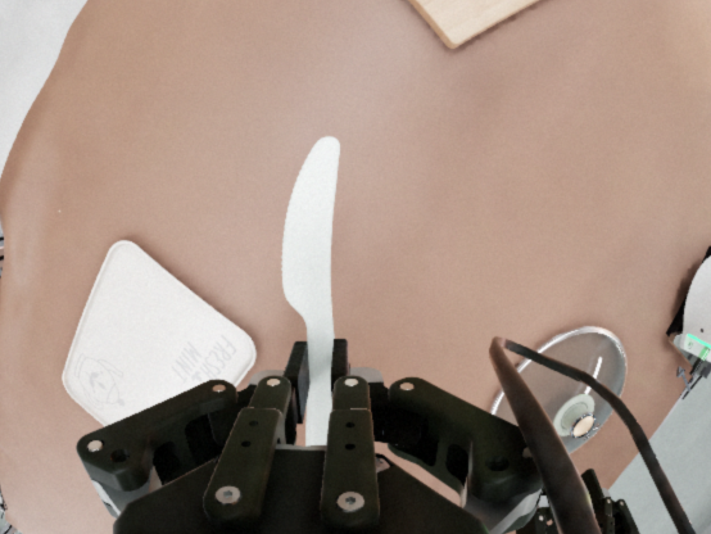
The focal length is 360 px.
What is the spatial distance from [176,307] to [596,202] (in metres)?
0.53

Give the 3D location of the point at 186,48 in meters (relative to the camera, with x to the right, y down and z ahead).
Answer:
(-0.190, -0.242, 0.313)

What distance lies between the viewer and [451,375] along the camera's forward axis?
414 mm

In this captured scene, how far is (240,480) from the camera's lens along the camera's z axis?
0.07m

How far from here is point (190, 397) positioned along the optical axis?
10.3 cm

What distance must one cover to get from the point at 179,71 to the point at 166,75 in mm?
17

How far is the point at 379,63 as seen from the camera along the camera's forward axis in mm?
326

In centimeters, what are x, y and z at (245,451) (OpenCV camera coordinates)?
(-2.6, 4.5, 7.5)

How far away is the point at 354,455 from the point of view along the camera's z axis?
0.248 ft

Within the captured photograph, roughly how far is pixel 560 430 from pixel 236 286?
0.46m

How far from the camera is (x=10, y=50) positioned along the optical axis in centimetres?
29.5

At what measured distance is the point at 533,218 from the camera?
370mm

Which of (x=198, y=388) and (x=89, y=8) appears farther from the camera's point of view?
(x=89, y=8)

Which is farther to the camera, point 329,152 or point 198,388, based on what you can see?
point 329,152

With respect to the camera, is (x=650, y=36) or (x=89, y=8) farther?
(x=650, y=36)

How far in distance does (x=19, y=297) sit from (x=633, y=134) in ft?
2.99

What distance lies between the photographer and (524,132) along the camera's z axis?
0.35 meters
